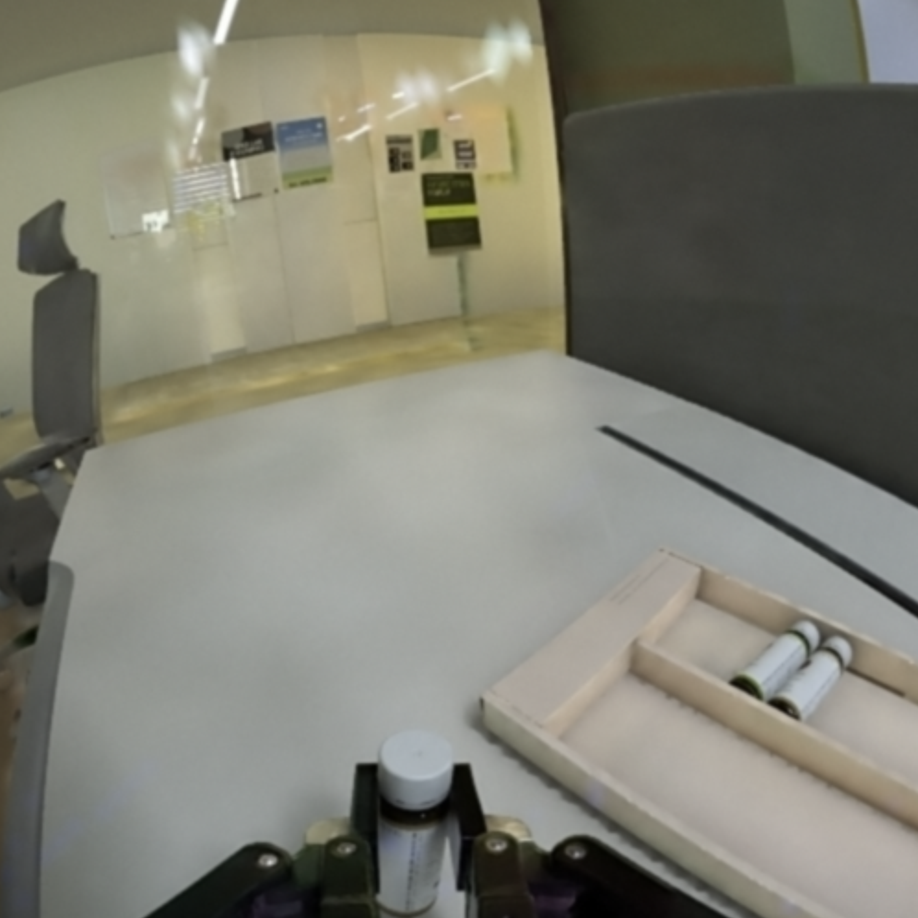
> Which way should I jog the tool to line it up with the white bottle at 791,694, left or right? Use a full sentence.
With respect to the fingers, the white bottle at 791,694 is located on the right.
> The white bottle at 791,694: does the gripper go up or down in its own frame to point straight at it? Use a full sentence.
To aim directly at the white bottle at 791,694, the end effector must shift, in its own frame, down.
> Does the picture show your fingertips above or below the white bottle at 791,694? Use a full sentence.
In the picture, the fingertips are below the white bottle at 791,694.
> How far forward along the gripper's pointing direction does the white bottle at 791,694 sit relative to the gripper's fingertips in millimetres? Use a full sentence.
Projected onto the approach axis, the distance from the fingertips to the white bottle at 791,694 comes to 67 millimeters.
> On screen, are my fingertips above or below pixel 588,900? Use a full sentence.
In the photo, the fingertips are above pixel 588,900.
